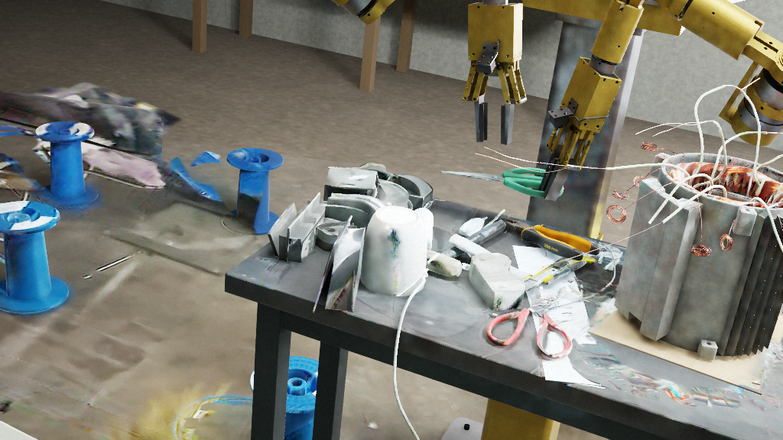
how far between the empty spool located at (255, 169) and the red handled scissors located at (541, 303)
A: 107 cm
B: 220 cm
C: 451 cm
D: 926 cm
B
Does the grey block located at (490, 275) surpass 10 cm in width?
A: Yes
B: No
B
